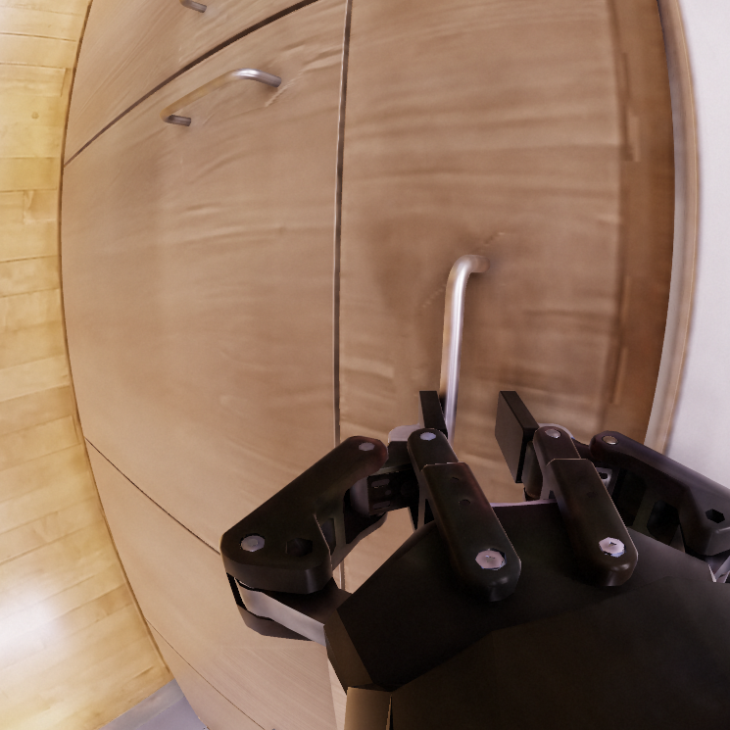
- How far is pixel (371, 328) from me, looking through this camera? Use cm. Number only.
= 20.6
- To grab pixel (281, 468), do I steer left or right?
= left
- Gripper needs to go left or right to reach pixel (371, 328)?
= left
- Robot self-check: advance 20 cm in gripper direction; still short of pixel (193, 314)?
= Nope.
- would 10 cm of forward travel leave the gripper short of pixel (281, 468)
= Nope.
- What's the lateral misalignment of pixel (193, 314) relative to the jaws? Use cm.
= 17.9 left
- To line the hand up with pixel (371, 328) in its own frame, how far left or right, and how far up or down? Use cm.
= 4.0 left / 2.4 up
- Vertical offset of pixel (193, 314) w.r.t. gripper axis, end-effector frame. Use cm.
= 1.7 up
